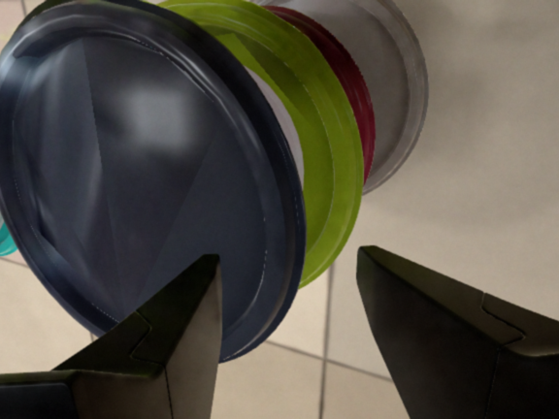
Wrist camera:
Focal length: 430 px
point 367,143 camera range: 0.223 meters
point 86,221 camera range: 0.158 meters
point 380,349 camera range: 0.096 meters
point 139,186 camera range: 0.141 meters
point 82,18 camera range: 0.117 meters
